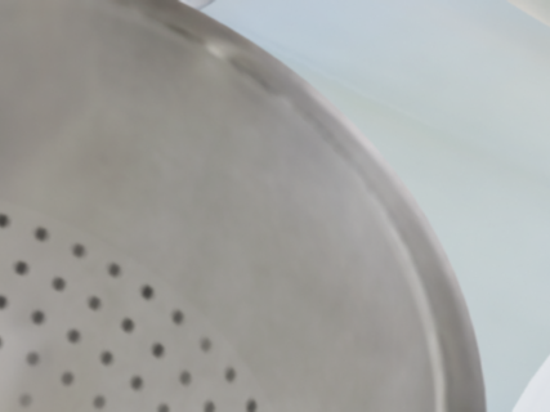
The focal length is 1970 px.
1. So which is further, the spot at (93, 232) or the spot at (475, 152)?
spot at (475, 152)
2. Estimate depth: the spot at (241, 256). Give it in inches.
16.3
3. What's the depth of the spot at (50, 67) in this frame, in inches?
16.5
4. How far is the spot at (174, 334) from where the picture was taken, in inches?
16.8
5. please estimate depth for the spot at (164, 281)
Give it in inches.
16.8
